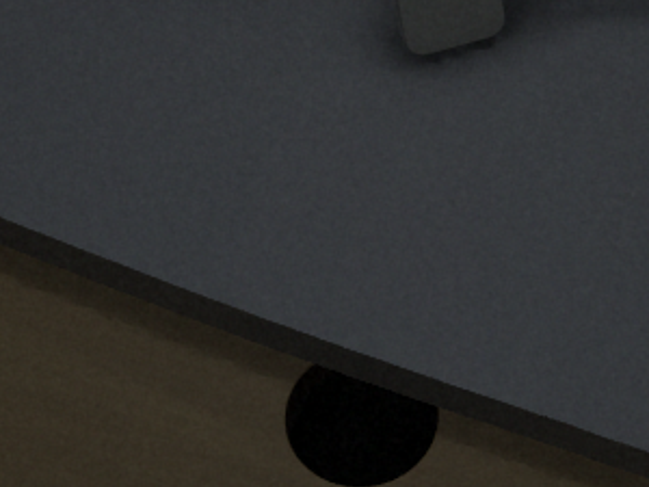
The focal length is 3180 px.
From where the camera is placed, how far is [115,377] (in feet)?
3.571

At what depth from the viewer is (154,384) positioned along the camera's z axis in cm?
108.6

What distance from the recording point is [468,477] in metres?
1.061

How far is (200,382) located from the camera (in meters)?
1.085

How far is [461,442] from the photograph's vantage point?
3.501ft

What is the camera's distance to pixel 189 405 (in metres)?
1.081

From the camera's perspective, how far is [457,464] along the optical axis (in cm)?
106.4

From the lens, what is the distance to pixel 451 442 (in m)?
1.067

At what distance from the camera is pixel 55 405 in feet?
3.560
